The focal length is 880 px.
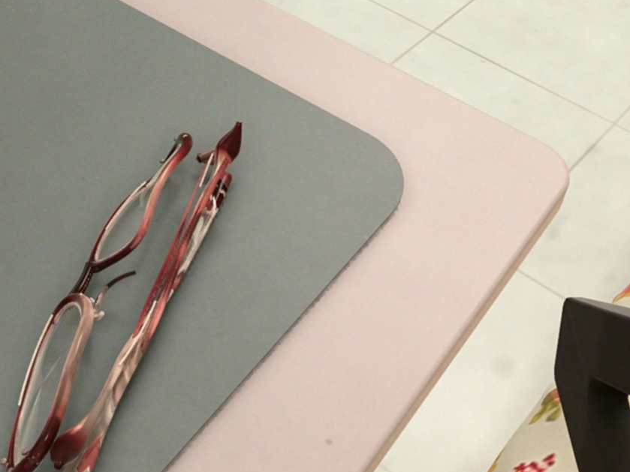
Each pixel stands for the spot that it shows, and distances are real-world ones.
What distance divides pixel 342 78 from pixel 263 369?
14.2 cm

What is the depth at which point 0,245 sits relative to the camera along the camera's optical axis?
0.988 ft

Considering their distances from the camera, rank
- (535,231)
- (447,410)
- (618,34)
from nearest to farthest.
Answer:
(535,231) → (447,410) → (618,34)

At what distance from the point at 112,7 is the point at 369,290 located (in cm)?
18.6

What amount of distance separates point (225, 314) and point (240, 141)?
0.195ft

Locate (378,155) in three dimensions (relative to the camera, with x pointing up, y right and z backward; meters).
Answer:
(0.030, 0.024, -0.334)

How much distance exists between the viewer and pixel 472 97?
4.103ft

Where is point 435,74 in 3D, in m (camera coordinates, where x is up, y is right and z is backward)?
(0.233, 0.173, -1.281)

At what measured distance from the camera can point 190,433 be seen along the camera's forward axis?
258mm

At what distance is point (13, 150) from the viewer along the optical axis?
331 mm

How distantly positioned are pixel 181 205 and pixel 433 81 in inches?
39.50

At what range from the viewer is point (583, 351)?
0.13 meters

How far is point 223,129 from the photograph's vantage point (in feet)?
1.12

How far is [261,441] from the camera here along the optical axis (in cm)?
26.0

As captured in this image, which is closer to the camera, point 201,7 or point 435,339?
point 435,339

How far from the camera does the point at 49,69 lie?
1.184 feet

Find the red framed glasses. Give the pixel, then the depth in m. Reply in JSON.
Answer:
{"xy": [131, 217], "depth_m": 0.289}

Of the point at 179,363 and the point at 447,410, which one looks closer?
the point at 179,363
